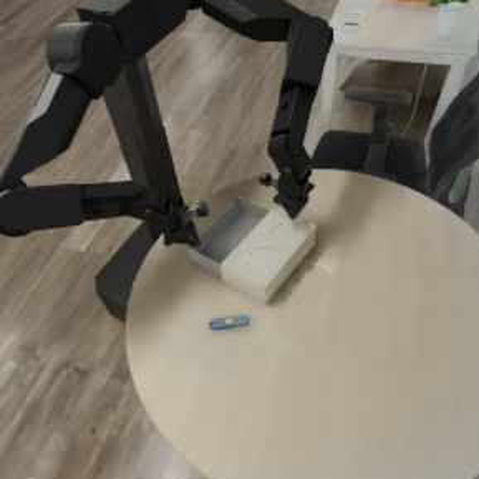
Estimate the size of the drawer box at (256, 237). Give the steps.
True size ≈ 26.0 cm
Edges: (224, 279), (280, 208)
Apparent size = √((280 - 224)² + (279 - 208)²) = 90 px
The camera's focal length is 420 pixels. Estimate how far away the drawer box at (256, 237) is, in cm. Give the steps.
Depth = focal length · true size / apparent size = 420 · 26.0 / 90 = 121.3 cm
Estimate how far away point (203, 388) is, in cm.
100.1
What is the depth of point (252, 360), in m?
1.026
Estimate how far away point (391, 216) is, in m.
1.231
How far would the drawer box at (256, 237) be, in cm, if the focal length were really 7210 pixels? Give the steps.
Depth = focal length · true size / apparent size = 7210 · 26.0 / 90 = 2082.9 cm
